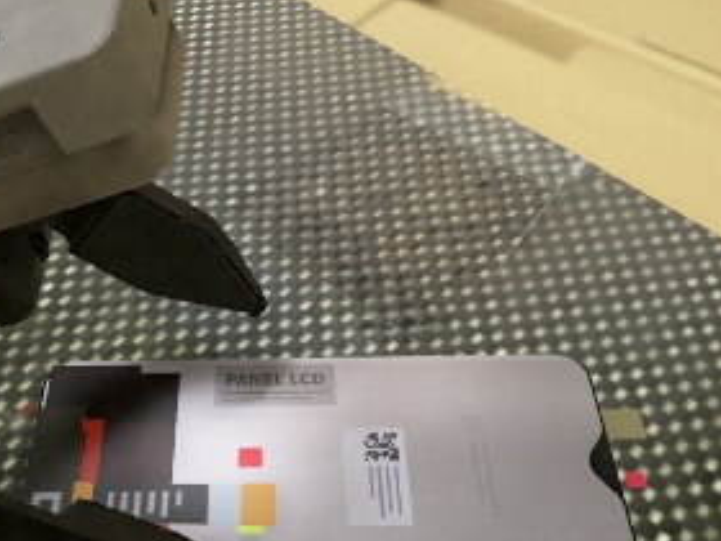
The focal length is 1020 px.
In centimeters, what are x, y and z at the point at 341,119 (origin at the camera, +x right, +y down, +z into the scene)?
(-0.7, -5.4, 36.3)

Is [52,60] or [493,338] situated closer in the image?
[52,60]

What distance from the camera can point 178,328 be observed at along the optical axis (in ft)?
0.963

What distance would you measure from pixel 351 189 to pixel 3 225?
18.2cm

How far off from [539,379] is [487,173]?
0.088m

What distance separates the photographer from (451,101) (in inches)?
14.66

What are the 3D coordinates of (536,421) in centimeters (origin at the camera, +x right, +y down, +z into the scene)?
(4.6, 4.0, 27.4)

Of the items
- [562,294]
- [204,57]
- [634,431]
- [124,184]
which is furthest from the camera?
[204,57]

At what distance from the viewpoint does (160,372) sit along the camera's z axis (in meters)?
0.279

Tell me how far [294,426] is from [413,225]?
8.7cm

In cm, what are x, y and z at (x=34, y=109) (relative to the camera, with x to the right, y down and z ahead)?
(-4.9, -2.4, 14.9)

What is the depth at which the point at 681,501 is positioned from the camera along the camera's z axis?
0.862 feet

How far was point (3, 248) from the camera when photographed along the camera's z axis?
18.2cm

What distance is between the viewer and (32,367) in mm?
281

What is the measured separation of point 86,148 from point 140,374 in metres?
0.137

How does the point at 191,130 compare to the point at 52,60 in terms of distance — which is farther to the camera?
the point at 191,130

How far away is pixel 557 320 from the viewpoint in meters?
0.302

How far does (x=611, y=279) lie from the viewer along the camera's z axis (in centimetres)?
31.4

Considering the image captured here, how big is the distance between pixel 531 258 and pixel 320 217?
67 mm

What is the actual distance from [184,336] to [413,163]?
0.105 m

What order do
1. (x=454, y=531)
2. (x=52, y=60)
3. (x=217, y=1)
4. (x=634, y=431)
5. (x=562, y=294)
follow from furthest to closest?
(x=217, y=1) → (x=562, y=294) → (x=634, y=431) → (x=454, y=531) → (x=52, y=60)

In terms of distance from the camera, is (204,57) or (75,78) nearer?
(75,78)

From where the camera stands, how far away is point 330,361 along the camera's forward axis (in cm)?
28.5
